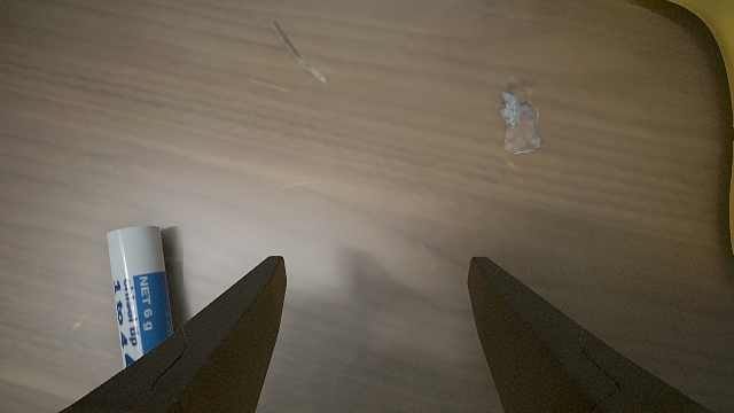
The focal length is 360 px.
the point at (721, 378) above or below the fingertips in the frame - below
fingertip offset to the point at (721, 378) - right 14 centimetres, down 6 centimetres, forward 1 centimetre
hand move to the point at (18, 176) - left 16 centimetres, up 0 centimetres, forward 6 centimetres
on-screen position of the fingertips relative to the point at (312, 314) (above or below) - above
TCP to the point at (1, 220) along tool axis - 5 centimetres
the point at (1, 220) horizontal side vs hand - left
